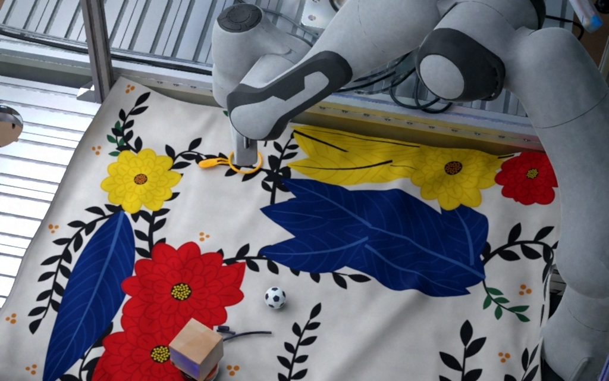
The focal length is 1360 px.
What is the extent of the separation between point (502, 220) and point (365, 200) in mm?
237

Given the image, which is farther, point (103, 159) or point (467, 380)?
point (103, 159)

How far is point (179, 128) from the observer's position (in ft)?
7.98

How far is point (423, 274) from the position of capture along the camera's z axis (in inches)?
88.56

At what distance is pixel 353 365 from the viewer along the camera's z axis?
214.4cm

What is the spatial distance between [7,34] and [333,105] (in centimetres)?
60.6

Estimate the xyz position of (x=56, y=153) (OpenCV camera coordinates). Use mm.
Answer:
(-437, -65, 2400)

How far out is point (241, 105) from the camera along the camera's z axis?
202.9 centimetres

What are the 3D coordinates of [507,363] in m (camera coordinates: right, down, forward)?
(0.319, 0.271, 2.140)

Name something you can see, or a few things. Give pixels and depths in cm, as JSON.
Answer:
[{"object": "yellow-orange bubble wand", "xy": [201, 163], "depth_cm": 238.2}, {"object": "wooden cube", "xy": [197, 359], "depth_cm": 205.3}]

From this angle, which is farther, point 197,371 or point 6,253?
point 6,253

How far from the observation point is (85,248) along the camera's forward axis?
2277 mm

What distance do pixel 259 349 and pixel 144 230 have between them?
0.996 ft

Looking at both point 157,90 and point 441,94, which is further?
point 157,90

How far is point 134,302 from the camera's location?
2.21 metres

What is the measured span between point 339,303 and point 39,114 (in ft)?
2.18

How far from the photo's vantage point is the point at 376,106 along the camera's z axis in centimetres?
238.5

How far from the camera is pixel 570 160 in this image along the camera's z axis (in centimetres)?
177.9
